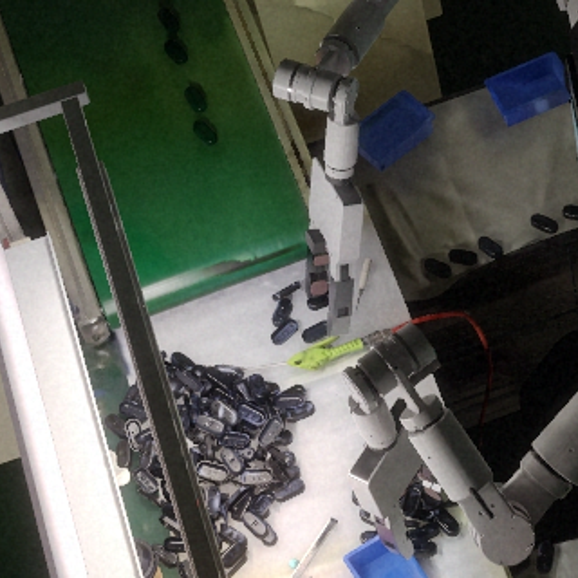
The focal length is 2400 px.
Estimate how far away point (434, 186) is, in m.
4.615
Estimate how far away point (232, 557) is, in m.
3.964
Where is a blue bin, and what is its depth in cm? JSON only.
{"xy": [535, 93], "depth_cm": 469.6}
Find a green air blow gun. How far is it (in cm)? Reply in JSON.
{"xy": [311, 360], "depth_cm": 416.2}
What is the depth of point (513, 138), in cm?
464.8
